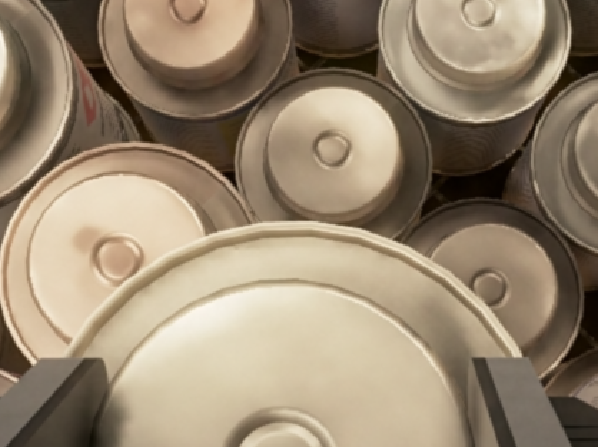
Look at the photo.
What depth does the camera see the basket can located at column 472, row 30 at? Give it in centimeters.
Depth: 39.4 cm.

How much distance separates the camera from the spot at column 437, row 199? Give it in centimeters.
Looks like 48.8 cm.

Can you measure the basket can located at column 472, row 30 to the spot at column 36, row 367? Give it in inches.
Just about 11.1 in.

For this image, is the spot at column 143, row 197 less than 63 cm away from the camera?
yes

